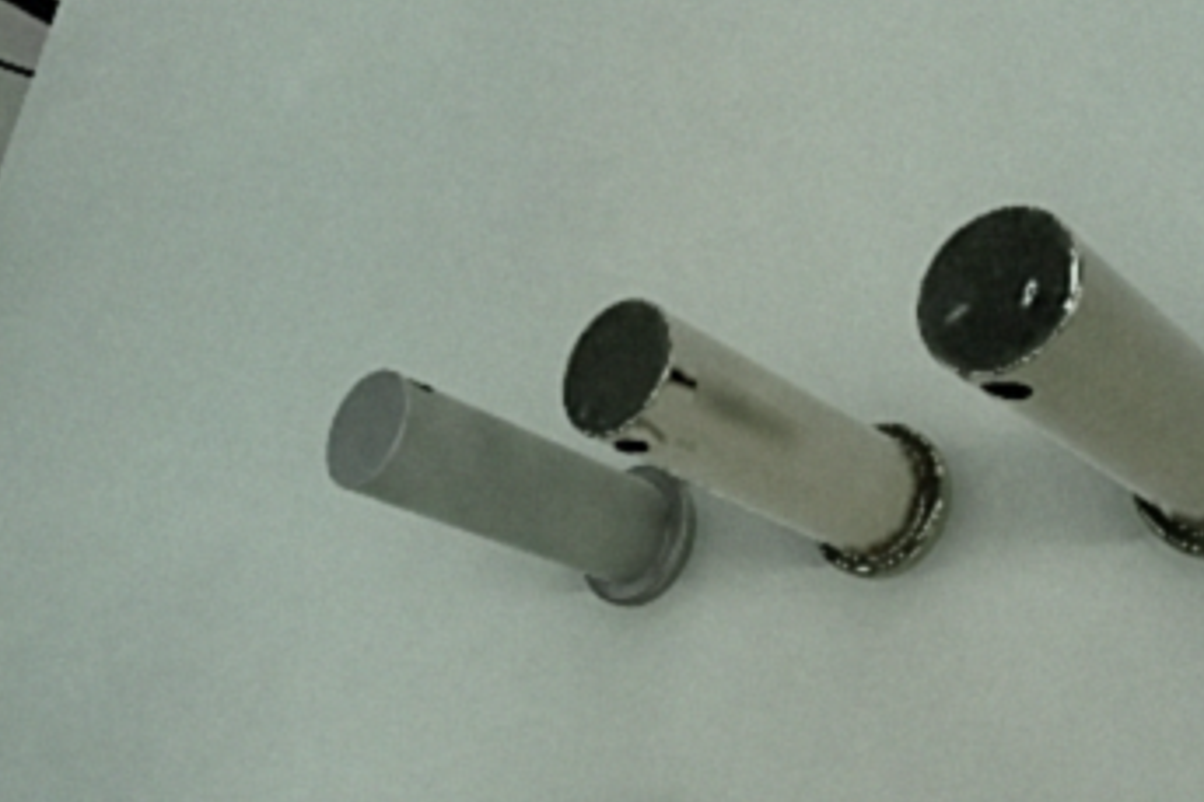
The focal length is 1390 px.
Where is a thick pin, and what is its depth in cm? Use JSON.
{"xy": [470, 481], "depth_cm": 21.9}
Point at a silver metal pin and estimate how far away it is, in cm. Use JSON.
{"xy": [691, 379], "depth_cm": 17.9}
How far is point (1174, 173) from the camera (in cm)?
21.3
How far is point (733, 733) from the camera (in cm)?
22.9
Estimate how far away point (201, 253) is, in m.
0.428
